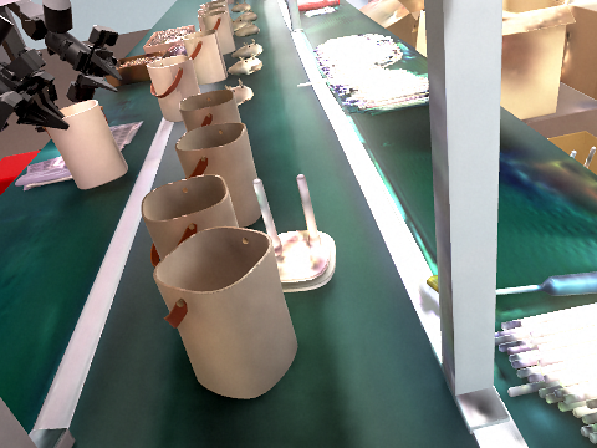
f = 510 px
Input: The beige container at (86, 158) from pixel (192, 346), distance? Use cm.
Output: 62.4 centimeters
Input: Which is closer to where the photo was taken from, pixel (325, 264) or the blue screwdriver at (572, 286)?
Output: the blue screwdriver at (572, 286)
Input: what depth is the beige container at (86, 158) at
Use cm.
Output: 100.8 centimeters
Input: Say the depth of the thin white cylinders at (361, 88). Use cm.
Output: 127.3 centimeters
Input: Estimate the real-world distance between the thin white cylinders at (361, 88) and pixel (178, 74). Use cm.
Output: 45.7 centimeters
Input: Which would the camera see as farther away: pixel (88, 87) or pixel (192, 346)?
Output: pixel (88, 87)
Input: Depth estimate for pixel (64, 11), please. Use cm.
Output: 116.5 centimeters
Input: Need the camera-distance difference: pixel (178, 74) minus pixel (210, 330). Use cm.
Output: 81.9 centimeters
